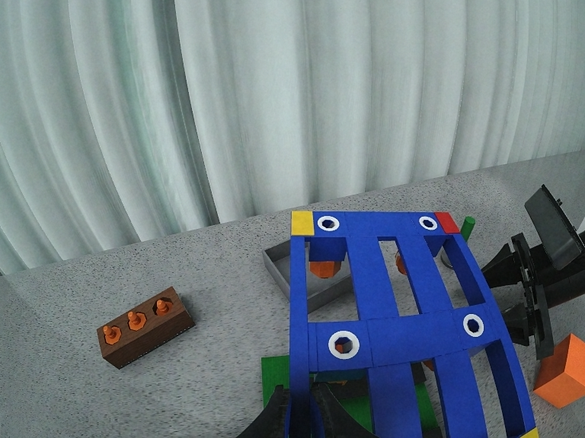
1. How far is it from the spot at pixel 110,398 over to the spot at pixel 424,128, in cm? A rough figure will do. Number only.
77
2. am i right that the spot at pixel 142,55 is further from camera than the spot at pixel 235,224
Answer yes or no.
No.
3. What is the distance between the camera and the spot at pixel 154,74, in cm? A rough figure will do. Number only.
29
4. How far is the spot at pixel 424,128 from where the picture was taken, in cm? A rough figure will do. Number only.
53
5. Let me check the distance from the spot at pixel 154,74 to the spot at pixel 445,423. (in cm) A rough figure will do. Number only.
46
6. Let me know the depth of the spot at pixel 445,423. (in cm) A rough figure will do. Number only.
7
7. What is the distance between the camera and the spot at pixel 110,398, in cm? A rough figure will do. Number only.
20
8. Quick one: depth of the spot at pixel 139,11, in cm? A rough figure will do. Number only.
23
